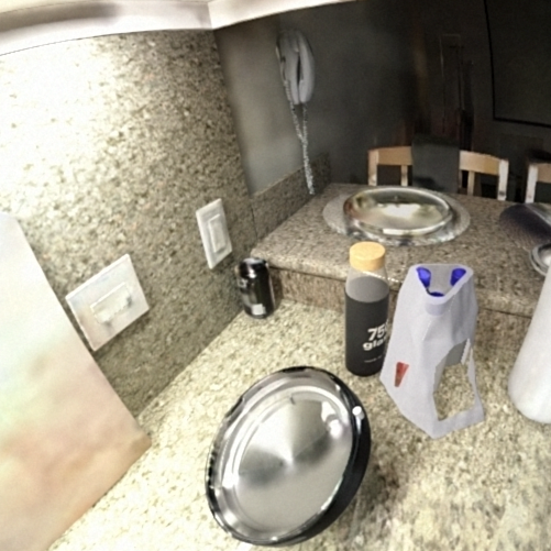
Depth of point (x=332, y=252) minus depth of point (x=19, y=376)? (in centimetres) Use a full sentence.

Relative to point (x=19, y=376), point (x=332, y=252) is further back by 38.9 centimeters.

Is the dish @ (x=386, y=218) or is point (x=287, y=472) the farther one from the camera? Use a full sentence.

For the dish @ (x=386, y=218) versus point (x=287, y=472), the deeper object is the dish @ (x=386, y=218).

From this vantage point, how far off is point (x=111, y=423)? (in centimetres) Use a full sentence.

Point (x=111, y=423) has a depth from the camera of 42.9 centimeters.

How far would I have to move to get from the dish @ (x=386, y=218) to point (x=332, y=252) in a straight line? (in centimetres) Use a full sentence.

Going straight from the dish @ (x=386, y=218) to point (x=332, y=252) covers 19.2 centimeters.

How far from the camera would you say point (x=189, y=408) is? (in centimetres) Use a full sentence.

The z-distance from the camera to point (x=189, y=408) is 55.5 centimeters.

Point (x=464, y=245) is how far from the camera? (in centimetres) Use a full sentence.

Point (x=464, y=245) has a depth from the camera of 66.1 centimeters.

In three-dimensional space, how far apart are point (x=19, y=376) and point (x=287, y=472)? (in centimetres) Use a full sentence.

The direct distance between point (x=19, y=376) and point (x=287, y=472) works out to 35.3 centimeters.

